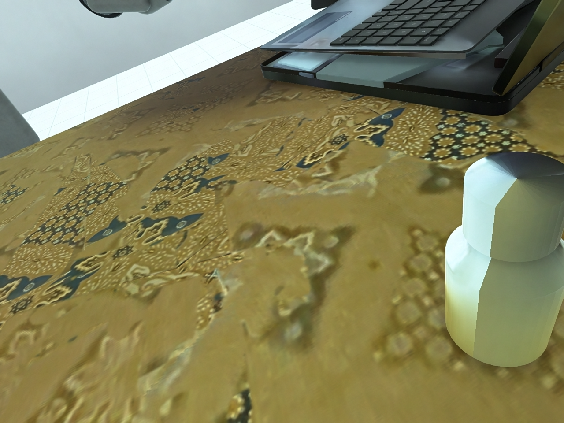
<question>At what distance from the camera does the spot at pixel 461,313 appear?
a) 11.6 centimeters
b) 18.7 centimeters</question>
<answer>a</answer>
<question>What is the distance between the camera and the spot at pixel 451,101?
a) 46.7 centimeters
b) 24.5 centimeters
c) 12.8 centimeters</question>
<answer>b</answer>
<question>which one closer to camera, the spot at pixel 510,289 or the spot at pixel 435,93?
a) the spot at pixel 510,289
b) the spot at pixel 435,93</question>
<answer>a</answer>
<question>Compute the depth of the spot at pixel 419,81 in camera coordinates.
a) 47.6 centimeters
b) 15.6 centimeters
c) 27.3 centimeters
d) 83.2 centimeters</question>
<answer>c</answer>
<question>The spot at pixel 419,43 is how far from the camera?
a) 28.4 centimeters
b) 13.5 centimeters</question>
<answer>a</answer>
